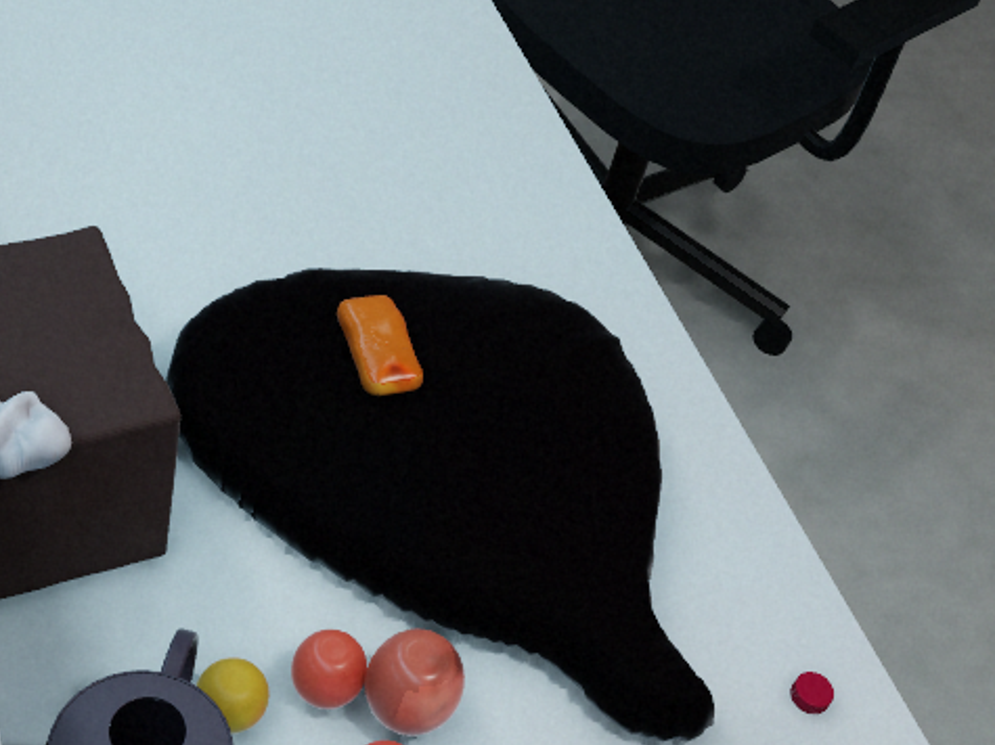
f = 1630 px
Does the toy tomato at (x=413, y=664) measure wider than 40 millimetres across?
yes

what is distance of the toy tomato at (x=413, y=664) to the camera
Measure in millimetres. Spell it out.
one thousand one hundred twenty millimetres

